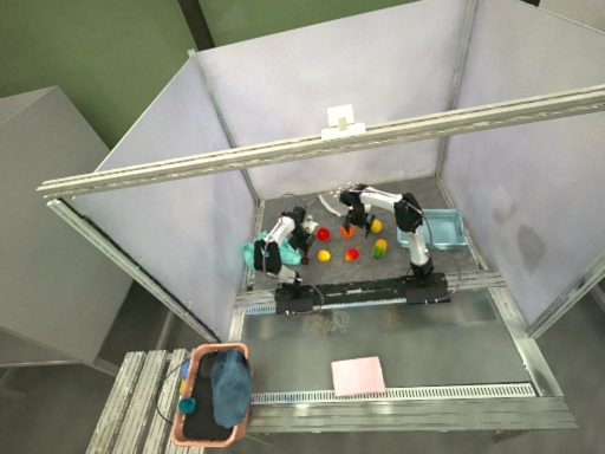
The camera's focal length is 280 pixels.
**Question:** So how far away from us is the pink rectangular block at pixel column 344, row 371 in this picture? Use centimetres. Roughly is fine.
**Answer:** 111 centimeters

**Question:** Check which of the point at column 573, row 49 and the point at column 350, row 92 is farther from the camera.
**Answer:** the point at column 350, row 92

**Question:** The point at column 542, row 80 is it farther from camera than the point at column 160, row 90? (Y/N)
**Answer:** N

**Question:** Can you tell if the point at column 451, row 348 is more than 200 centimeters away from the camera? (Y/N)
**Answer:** N

